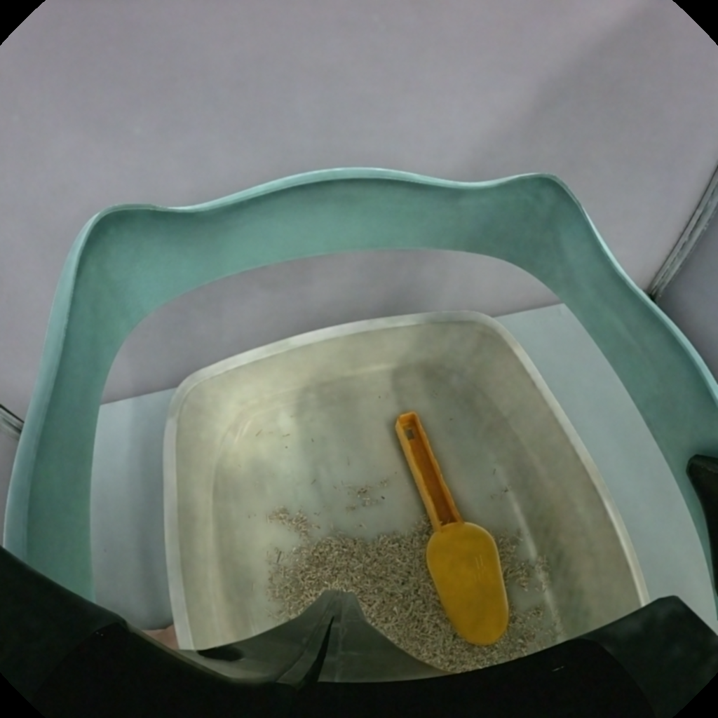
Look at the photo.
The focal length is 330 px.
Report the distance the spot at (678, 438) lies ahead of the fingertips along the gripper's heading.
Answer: 35 mm
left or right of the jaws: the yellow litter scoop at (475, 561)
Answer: right
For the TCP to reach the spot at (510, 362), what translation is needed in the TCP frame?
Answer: 147 mm to the right; 30 mm up; 200 mm forward
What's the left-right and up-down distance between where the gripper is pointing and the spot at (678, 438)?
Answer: 193 mm to the right; 25 mm up
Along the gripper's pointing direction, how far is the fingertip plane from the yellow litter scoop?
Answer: 92 mm
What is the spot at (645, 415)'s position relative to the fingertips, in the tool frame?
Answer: 188 mm to the right; 29 mm up; 64 mm forward
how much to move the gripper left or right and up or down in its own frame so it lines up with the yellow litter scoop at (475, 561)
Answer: 96 mm to the right; 99 mm down
